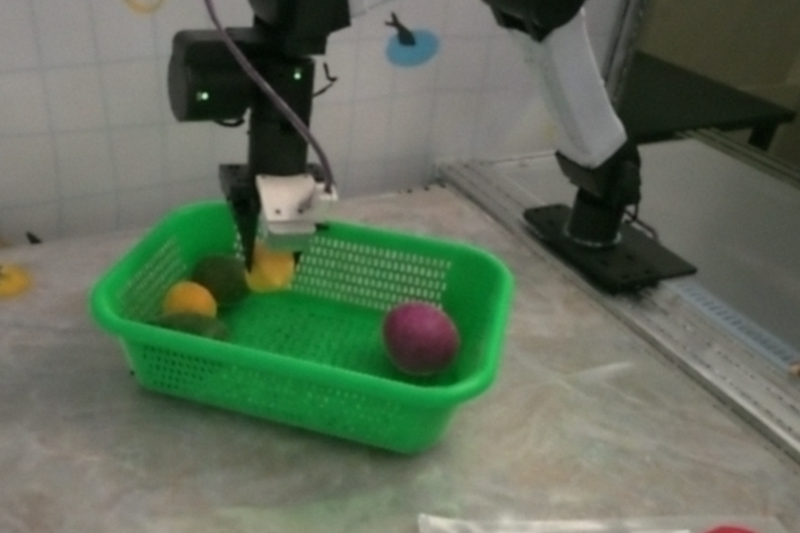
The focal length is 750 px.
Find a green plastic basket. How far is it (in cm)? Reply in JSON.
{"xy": [462, 300], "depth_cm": 79.4}
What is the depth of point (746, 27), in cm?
199.3
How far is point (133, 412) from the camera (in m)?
0.71
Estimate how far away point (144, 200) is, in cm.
106.6
